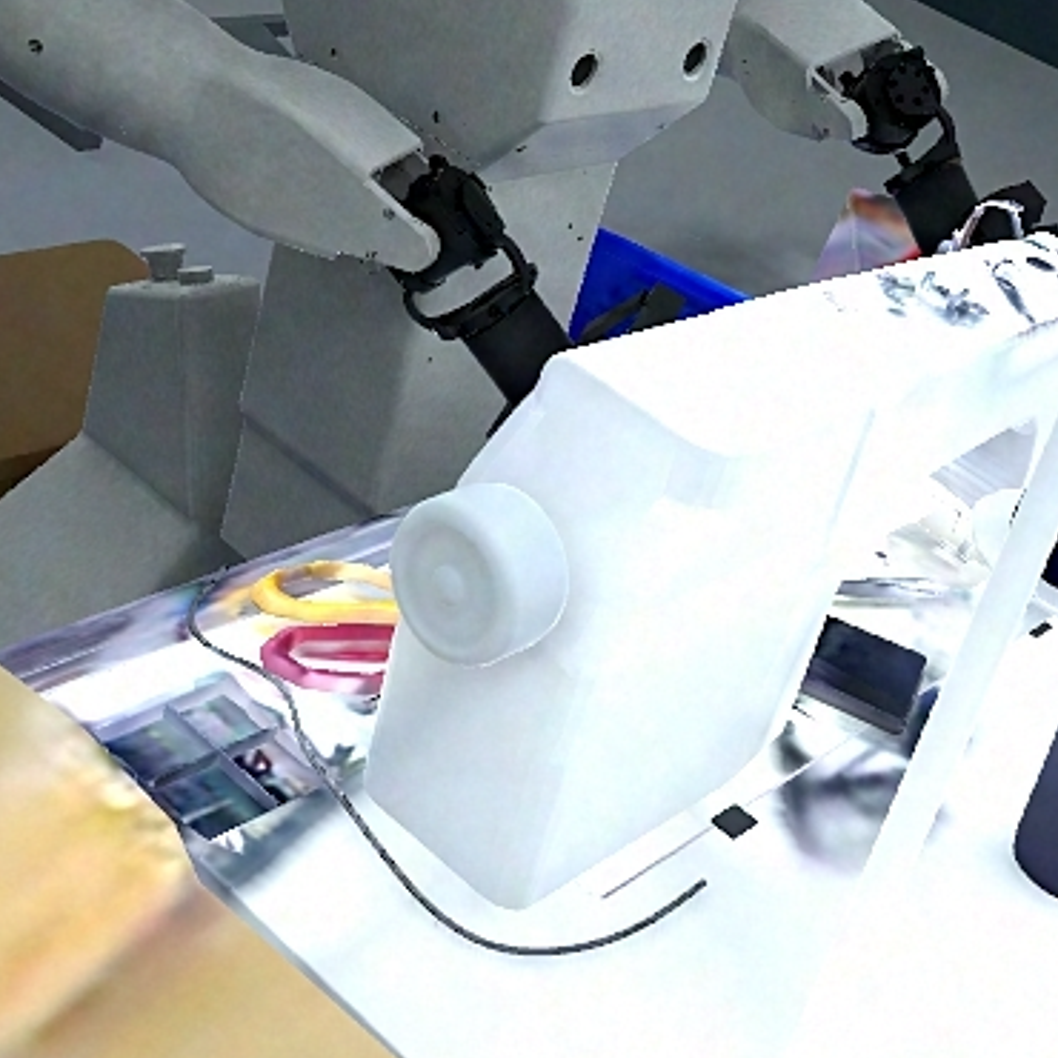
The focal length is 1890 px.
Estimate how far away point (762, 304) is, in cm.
106.1
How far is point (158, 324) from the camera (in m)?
1.574
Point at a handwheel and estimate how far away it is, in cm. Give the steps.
Pixel: (473, 584)
Endpoints: (438, 494), (517, 651)
Apparent size = sqrt((517 - 438)^2 + (651 - 494)^2) = 176 px
Physical size: about 7.9 cm
Depth = focal length * physical size / apparent size = 1890 * 7.9 / 176 = 84.8 cm
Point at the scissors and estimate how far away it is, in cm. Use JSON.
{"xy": [338, 627], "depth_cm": 108.1}
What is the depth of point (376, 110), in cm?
122.0
